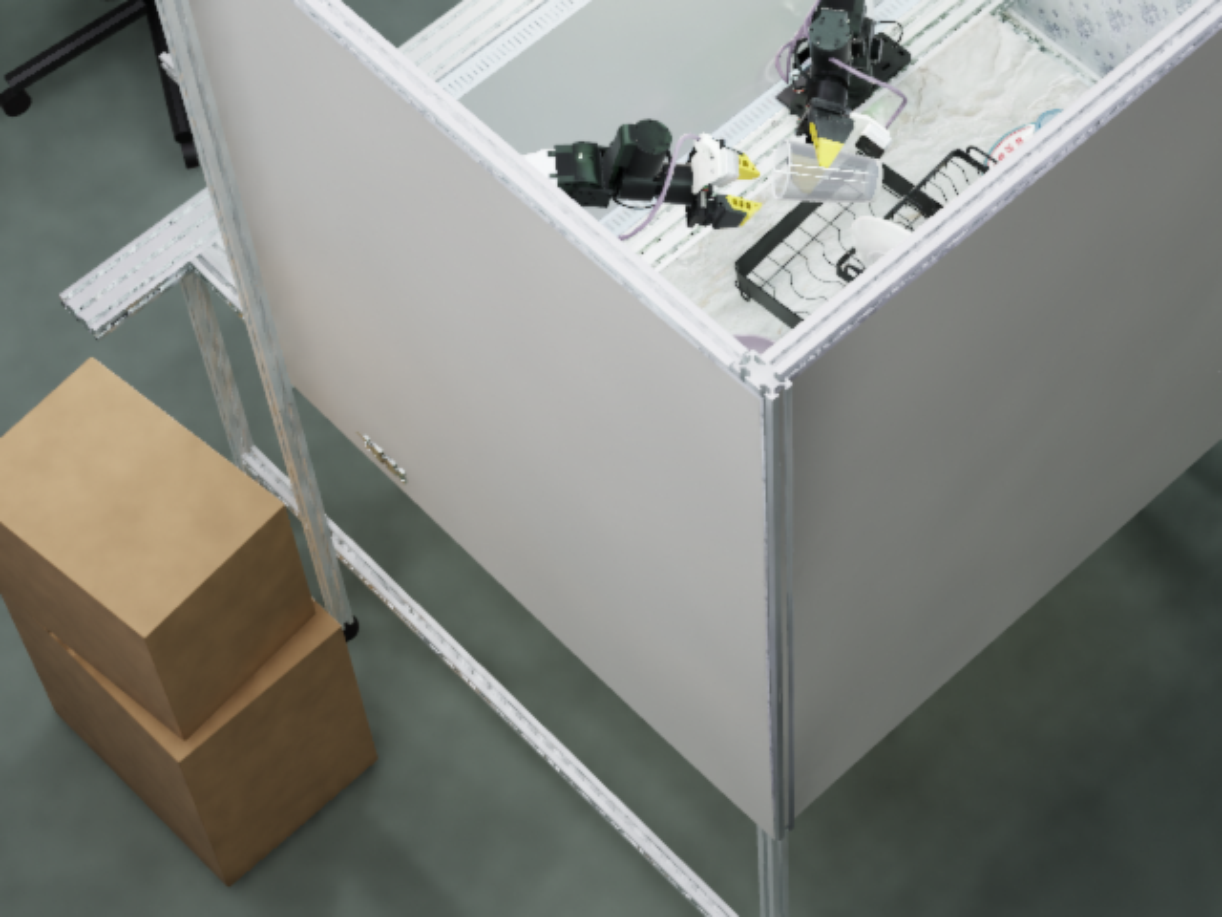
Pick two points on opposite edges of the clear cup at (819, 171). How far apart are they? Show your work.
Real span ≈ 15.5 cm
Opposite edges: (773, 169), (882, 174)
Span in the image = sqrt((882 - 773)^2 + (174 - 169)^2) = 109 px
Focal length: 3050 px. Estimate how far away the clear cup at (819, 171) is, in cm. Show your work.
Depth = focal length * real span / span in the image = 3050 * 15.5 / 109 = 433.7 cm
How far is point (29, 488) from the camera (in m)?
4.35
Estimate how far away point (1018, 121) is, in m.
4.58
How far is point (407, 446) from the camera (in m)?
4.22
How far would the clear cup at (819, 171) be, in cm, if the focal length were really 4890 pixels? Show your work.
Depth = focal length * real span / span in the image = 4890 * 15.5 / 109 = 695.4 cm
